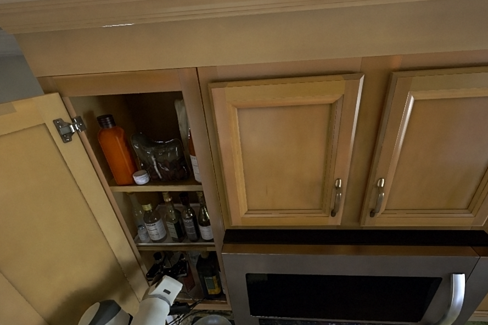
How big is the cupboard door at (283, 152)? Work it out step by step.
Real size ~ 32.1 cm
Edge pixels: (219, 157), (352, 148)
Size in pixels = sqrt((352 - 219)**2 + (157 - 148)**2) = 133 px
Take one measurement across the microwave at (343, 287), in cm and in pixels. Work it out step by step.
Real size ~ 66.0 cm
Edge pixels: (227, 286), (464, 289)
Size in pixels = sqrt((464 - 227)**2 + (289 - 286)**2) = 237 px
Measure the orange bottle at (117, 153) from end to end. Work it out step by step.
Real size ~ 17.2 cm
Edge pixels: (108, 128), (129, 183)
Size in pixels = sqrt((129 - 108)**2 + (183 - 128)**2) = 59 px
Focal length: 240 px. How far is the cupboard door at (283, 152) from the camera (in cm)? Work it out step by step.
Distance = focal length * real size / size in pixels = 240 * 32.1 / 133 = 57.9 cm
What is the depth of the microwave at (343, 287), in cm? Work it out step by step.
Distance = focal length * real size / size in pixels = 240 * 66.0 / 237 = 66.8 cm
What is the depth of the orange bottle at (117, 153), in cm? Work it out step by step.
Distance = focal length * real size / size in pixels = 240 * 17.2 / 59 = 70.0 cm
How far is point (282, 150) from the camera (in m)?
0.583
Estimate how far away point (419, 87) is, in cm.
47.8
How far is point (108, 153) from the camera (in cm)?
67.5
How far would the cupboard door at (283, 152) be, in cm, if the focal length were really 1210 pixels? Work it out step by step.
Distance = focal length * real size / size in pixels = 1210 * 32.1 / 133 = 292.0 cm
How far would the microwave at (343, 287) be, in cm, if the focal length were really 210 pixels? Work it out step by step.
Distance = focal length * real size / size in pixels = 210 * 66.0 / 237 = 58.5 cm
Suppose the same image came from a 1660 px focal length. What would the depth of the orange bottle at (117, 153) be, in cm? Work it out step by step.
Distance = focal length * real size / size in pixels = 1660 * 17.2 / 59 = 483.9 cm
